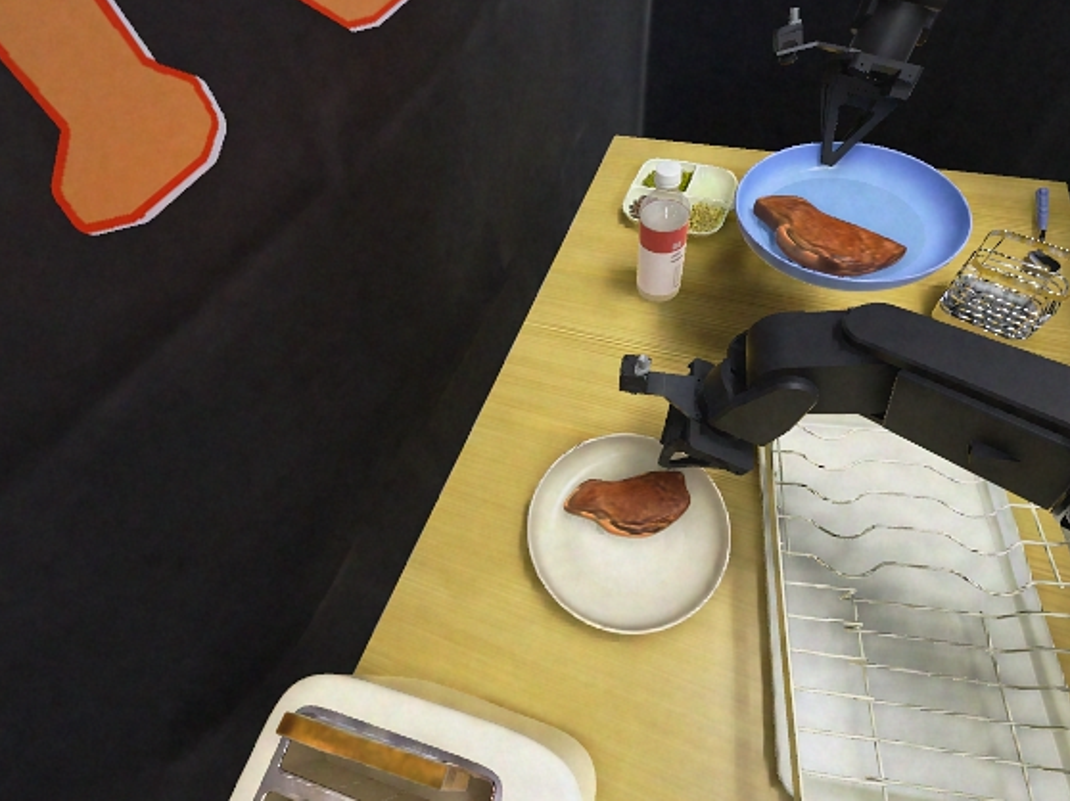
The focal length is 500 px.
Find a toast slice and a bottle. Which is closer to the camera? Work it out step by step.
Toast slice: pixel (422, 773), depth ≈ 30.0 cm
Bottle: pixel (654, 248), depth ≈ 64.6 cm
Compare the depths: 30.0 < 64.6
Answer: toast slice
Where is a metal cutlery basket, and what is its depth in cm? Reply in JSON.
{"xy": [976, 319], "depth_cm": 65.0}
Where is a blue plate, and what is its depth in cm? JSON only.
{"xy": [930, 205], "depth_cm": 51.9}
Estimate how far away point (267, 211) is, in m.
0.394
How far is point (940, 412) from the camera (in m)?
0.320
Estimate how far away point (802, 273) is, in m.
0.465
